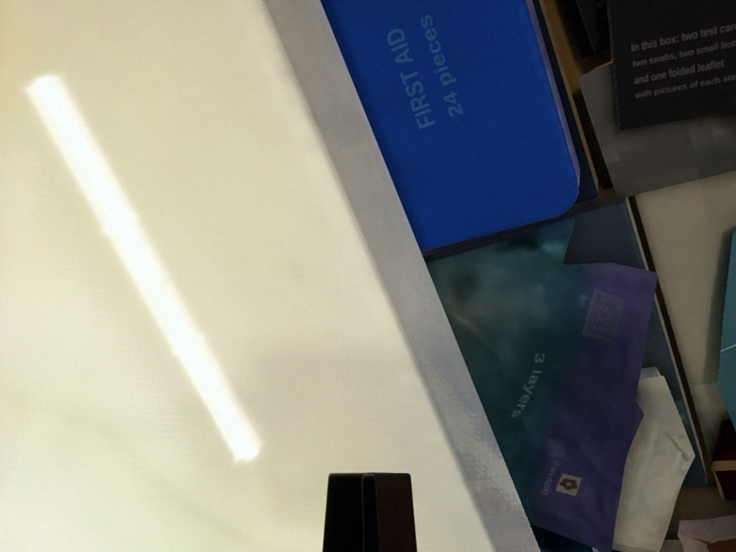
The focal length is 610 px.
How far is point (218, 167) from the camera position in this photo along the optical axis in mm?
180

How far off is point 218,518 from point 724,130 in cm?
27.7

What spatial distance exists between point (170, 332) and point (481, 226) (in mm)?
164

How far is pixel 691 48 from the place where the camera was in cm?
25.2

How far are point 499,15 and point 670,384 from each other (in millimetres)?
219

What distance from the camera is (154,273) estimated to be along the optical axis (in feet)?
0.68

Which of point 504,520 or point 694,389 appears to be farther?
point 694,389

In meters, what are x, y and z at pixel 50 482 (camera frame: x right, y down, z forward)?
(-0.147, 0.095, 0.282)

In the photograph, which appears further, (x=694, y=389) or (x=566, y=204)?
(x=694, y=389)

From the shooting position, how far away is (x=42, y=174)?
20.4 cm

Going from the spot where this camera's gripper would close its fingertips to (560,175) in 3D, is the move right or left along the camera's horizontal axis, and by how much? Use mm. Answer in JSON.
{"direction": "right", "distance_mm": 90}

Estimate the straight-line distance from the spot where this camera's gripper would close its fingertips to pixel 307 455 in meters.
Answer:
0.13

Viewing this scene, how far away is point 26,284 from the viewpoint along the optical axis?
23.0 centimetres

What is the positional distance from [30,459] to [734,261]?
346 mm

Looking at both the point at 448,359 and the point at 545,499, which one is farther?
the point at 545,499

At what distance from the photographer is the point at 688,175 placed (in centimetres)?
29.9

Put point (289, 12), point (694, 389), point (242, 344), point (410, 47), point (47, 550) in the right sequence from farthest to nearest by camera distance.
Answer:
1. point (694, 389)
2. point (47, 550)
3. point (410, 47)
4. point (242, 344)
5. point (289, 12)

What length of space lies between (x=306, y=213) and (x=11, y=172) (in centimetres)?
11.0

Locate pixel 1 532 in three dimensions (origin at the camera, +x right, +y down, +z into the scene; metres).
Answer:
(-0.190, 0.133, 0.317)

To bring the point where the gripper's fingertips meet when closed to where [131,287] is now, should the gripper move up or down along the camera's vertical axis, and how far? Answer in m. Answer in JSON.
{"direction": "up", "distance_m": 0.034}

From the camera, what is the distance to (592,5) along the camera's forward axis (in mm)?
274

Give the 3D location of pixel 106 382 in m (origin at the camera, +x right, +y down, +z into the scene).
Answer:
(-0.102, 0.042, 0.239)

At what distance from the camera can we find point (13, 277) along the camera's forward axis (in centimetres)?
23.1

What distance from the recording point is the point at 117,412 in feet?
0.80

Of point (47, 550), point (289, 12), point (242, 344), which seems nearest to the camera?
point (289, 12)

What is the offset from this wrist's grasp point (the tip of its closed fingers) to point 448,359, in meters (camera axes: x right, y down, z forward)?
(0.028, -0.009, 0.115)

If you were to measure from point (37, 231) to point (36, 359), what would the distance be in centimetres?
6.0
